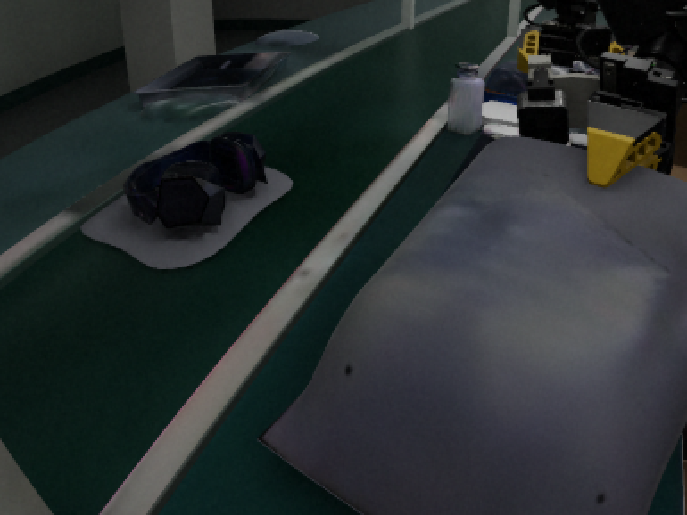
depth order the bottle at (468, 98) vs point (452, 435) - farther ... the bottle at (468, 98)
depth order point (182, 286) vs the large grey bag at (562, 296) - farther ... point (182, 286)
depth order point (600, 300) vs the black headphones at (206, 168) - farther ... the black headphones at (206, 168)
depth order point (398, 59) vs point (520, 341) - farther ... point (398, 59)
